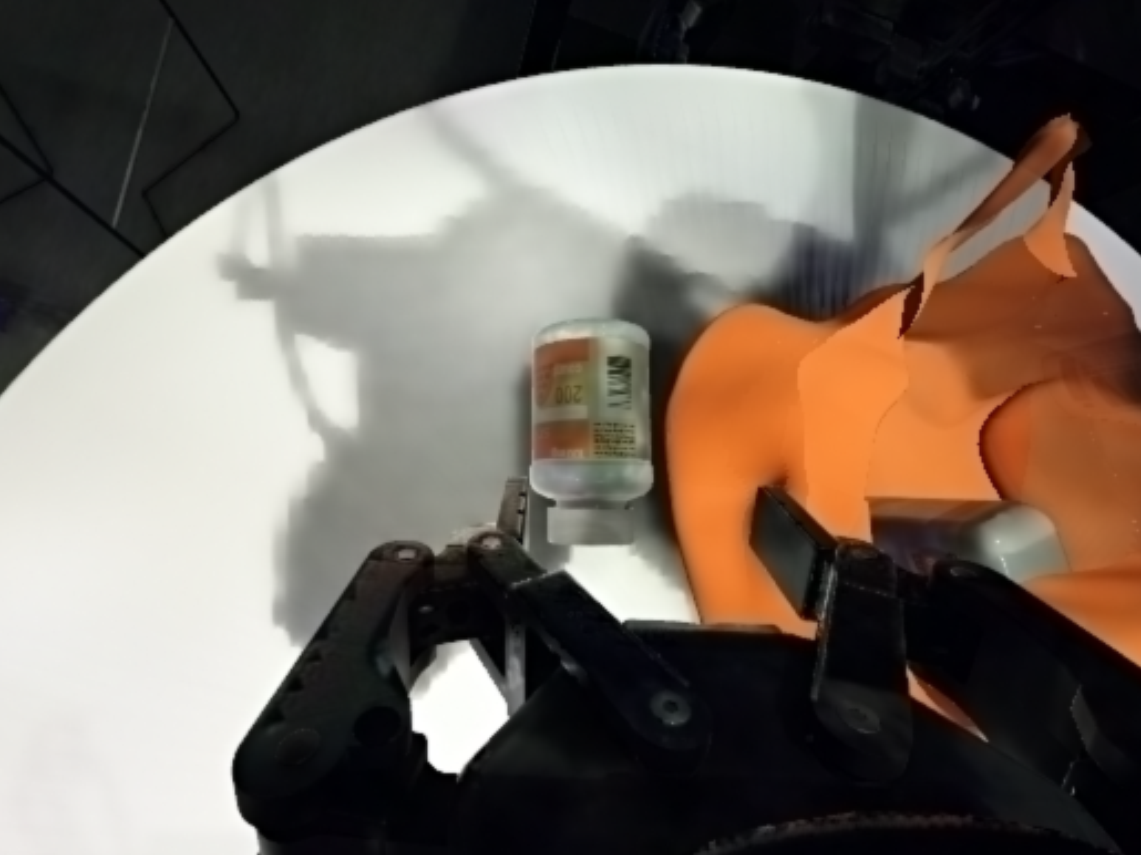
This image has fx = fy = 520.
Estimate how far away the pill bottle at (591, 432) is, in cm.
22.2
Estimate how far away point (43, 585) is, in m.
0.221
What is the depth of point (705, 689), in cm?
8.3
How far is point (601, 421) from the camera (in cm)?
21.8
